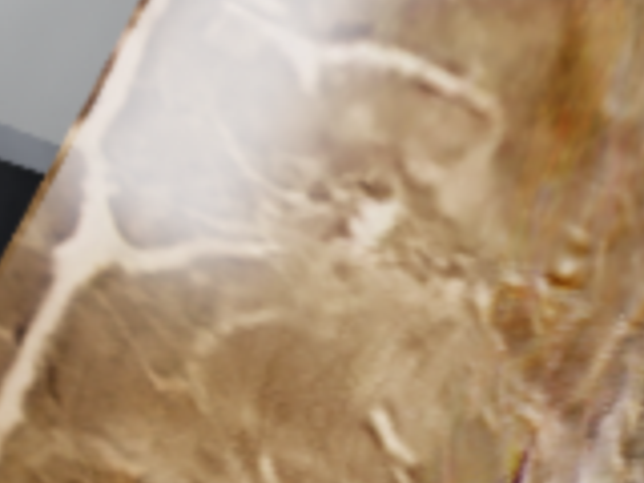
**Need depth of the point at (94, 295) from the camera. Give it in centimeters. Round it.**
About 29 centimeters.

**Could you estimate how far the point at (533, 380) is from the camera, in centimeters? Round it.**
About 27 centimeters.

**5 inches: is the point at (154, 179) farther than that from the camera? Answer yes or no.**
Yes.

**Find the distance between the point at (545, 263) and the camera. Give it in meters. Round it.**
About 0.27 meters.

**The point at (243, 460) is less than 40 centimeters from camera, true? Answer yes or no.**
Yes.

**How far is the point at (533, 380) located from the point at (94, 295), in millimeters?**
About 107 millimeters.

